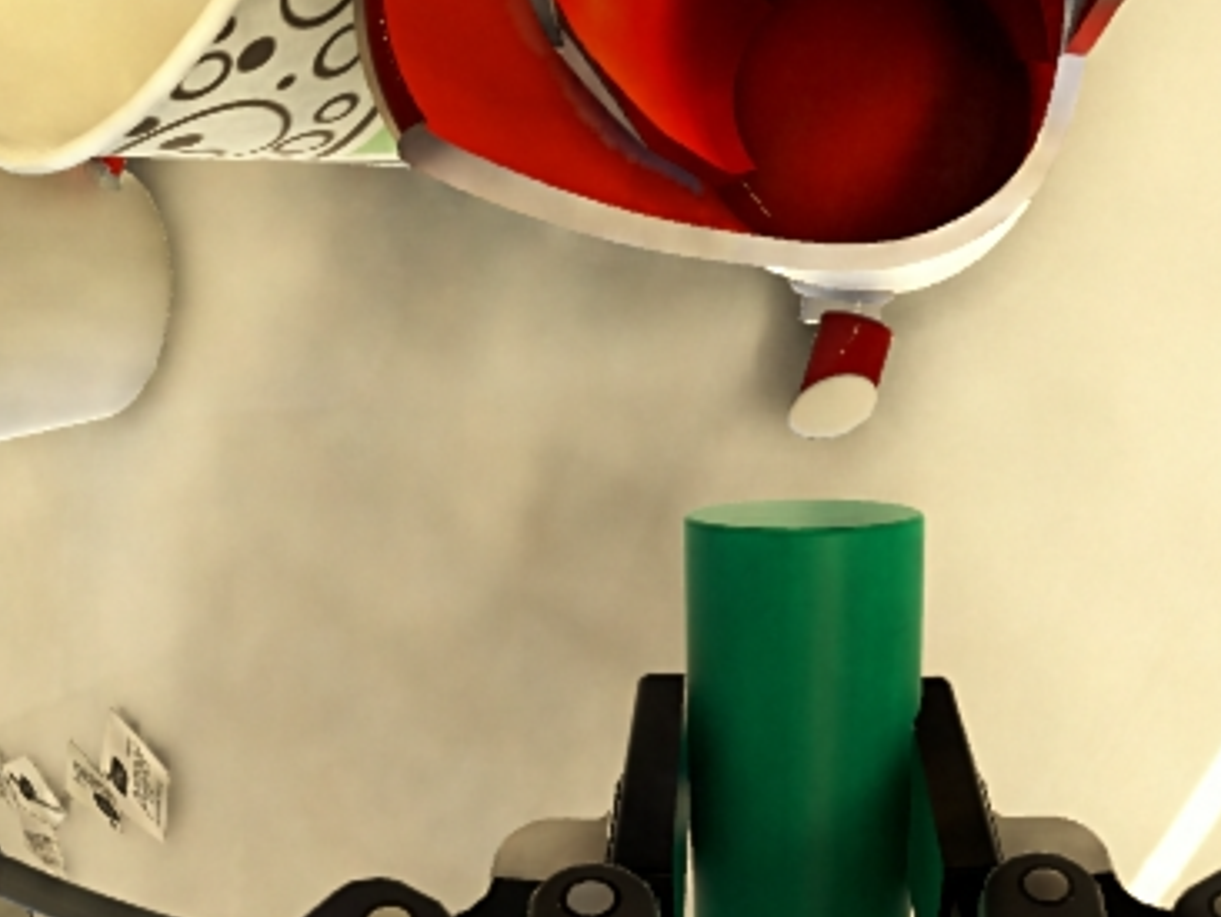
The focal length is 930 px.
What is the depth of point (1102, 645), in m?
0.18
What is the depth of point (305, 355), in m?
0.22
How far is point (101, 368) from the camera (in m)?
0.21
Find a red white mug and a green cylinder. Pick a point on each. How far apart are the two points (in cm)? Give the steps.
Red white mug: pixel (472, 101), depth ~ 9.8 cm
Green cylinder: pixel (815, 571), depth ~ 10.0 cm
Offset across the image ~ 6.6 cm
Depth offset = 10.0 - 9.8 = 0.2 cm
Straight-line distance = sqrt(offset across the image**2 + depth offset**2) = sqrt(6.6**2 + 0.2**2) = 6.6 cm
